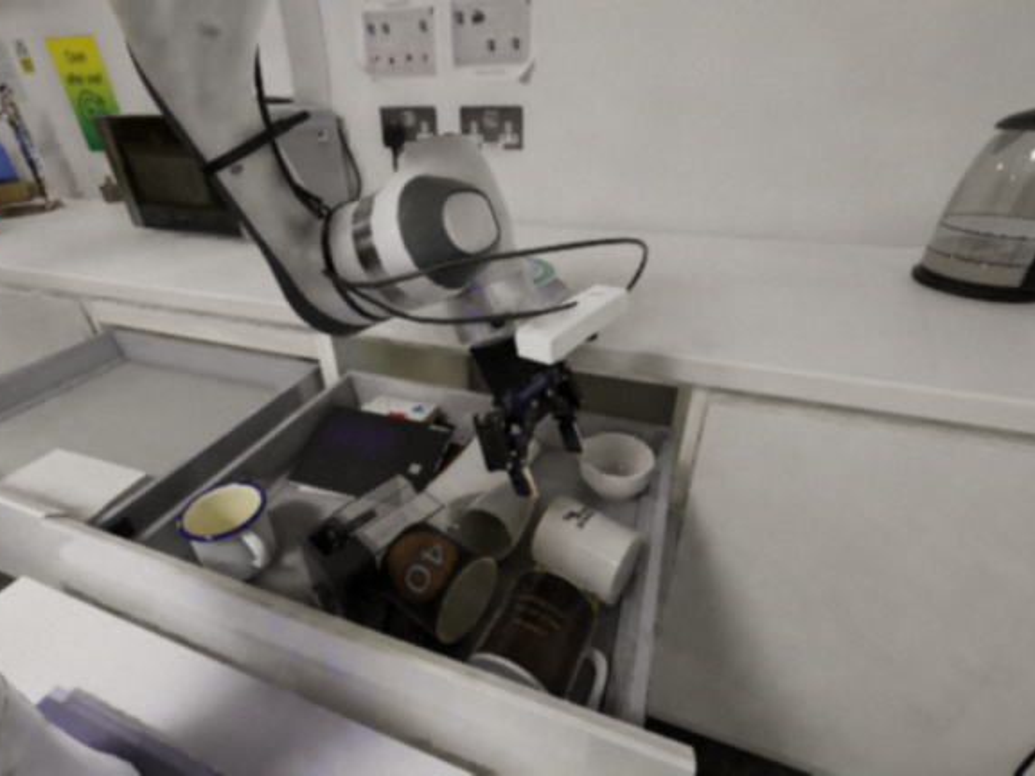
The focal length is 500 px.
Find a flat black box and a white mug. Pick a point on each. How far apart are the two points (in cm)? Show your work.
Flat black box: pixel (376, 455), depth ≈ 73.3 cm
White mug: pixel (590, 550), depth ≈ 51.7 cm
Offset across the image ≈ 27.9 cm
Depth offset = 73.3 - 51.7 = 21.6 cm
Distance = √(offset across the image² + depth offset²) = √(27.9² + 21.6²) = 35.3 cm
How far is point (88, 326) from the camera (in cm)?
105.0
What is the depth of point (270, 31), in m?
1.045
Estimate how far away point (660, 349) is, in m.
0.620
